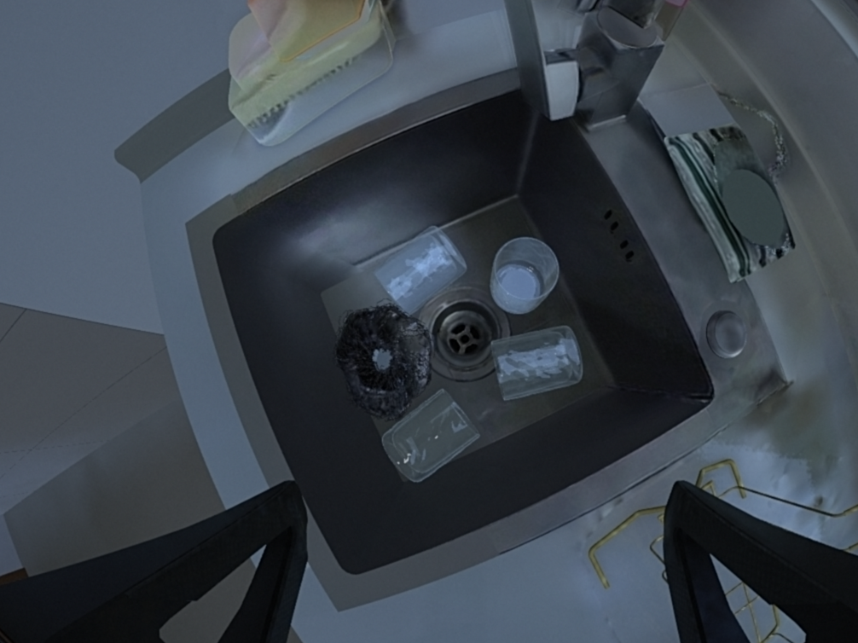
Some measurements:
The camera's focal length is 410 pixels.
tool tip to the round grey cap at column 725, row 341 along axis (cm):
18.5
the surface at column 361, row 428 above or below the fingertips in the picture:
above
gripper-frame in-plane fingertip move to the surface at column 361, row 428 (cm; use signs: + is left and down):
(+13.6, +17.6)
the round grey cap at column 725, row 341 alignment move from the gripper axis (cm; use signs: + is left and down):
(-18.4, +2.7)
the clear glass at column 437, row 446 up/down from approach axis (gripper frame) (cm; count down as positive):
+18.1
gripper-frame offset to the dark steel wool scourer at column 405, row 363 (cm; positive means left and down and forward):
(+7.1, +8.0, +26.1)
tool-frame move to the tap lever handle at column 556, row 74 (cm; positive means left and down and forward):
(-4.7, -15.3, +20.2)
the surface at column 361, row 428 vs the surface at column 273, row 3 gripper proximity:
surface at column 273, row 3
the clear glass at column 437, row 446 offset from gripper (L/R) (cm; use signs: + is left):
+4.8
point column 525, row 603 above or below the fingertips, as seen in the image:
below
